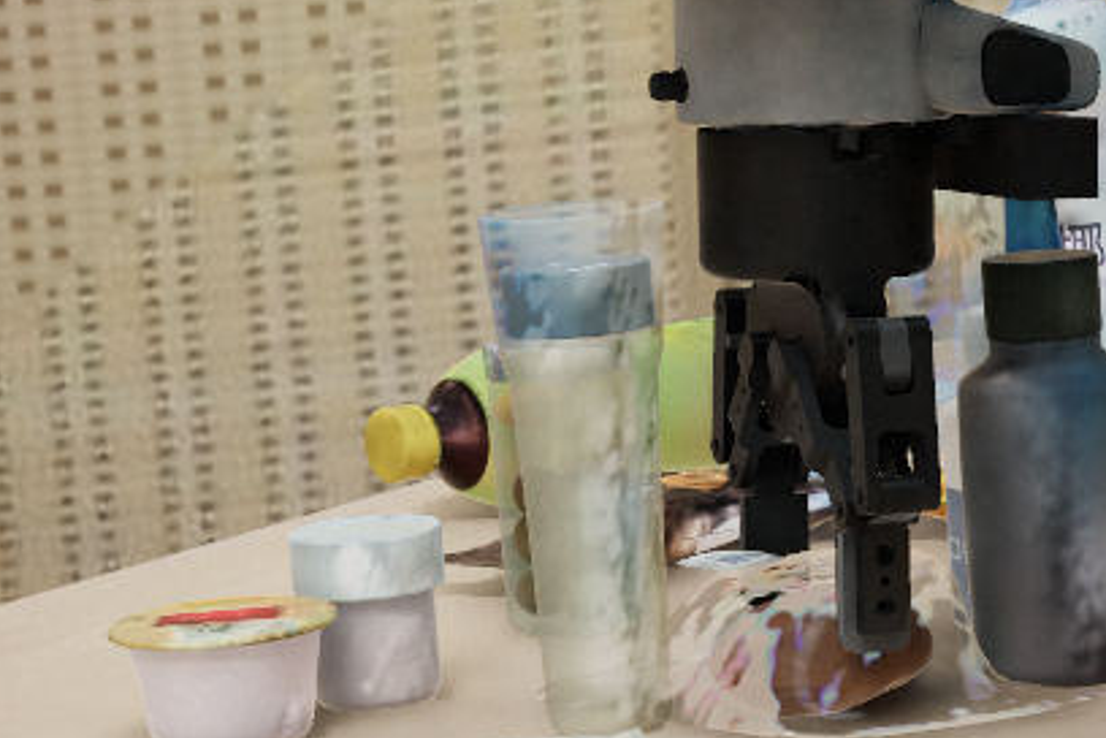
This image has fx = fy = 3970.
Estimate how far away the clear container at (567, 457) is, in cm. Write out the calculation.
Physical size ≈ 4.3 cm
Edges: (528, 545), (663, 533)
Size in the image = √((663 - 528)² + (545 - 533)²) = 136 px
Distance = focal length · physical size / size in the image = 3970 · 4.3 / 136 = 125.5 cm
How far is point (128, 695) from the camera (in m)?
1.372
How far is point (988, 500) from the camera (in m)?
1.264
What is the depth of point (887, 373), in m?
1.199
